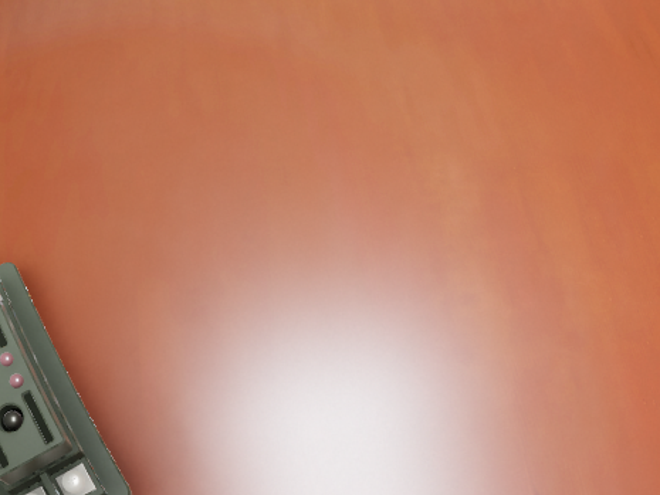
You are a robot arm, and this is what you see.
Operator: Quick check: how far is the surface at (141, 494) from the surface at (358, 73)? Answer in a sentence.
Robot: The surface at (141, 494) and the surface at (358, 73) are 19.9 centimetres apart.
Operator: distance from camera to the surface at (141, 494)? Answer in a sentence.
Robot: The distance from the camera to the surface at (141, 494) is 22.0 centimetres.
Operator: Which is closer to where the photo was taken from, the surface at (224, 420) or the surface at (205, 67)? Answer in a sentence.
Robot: Depth-wise, of the surface at (224, 420) and the surface at (205, 67), the nearer is the surface at (224, 420).
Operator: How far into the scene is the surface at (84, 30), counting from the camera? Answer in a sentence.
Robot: The distance from the camera to the surface at (84, 30) is 31.1 centimetres.
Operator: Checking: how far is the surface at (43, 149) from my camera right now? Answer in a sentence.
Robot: In camera coordinates, the surface at (43, 149) has a depth of 27.8 centimetres.
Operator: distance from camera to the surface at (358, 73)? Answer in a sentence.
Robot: The range from the camera to the surface at (358, 73) is 31.6 centimetres.
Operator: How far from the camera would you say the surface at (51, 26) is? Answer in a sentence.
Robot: From the viewpoint of this photo, the surface at (51, 26) is 31.1 centimetres away.
